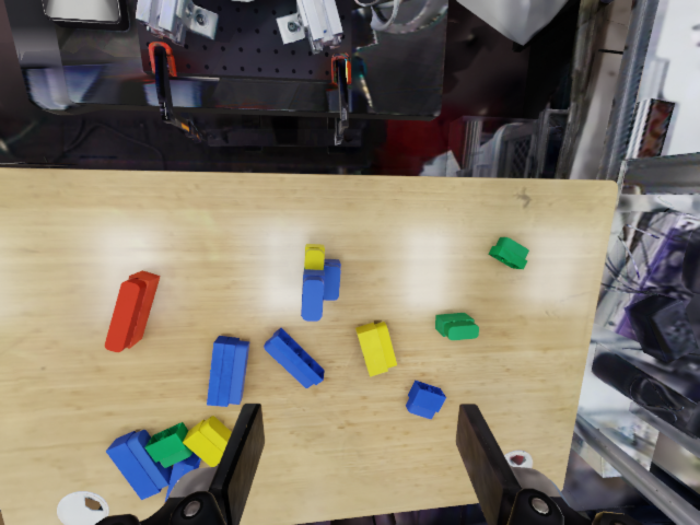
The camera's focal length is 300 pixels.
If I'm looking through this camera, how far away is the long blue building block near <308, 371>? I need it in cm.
56.2 cm

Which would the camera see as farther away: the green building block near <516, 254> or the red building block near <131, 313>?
the green building block

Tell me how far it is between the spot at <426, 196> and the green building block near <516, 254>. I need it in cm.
20.7 cm

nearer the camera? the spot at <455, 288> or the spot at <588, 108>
the spot at <455, 288>

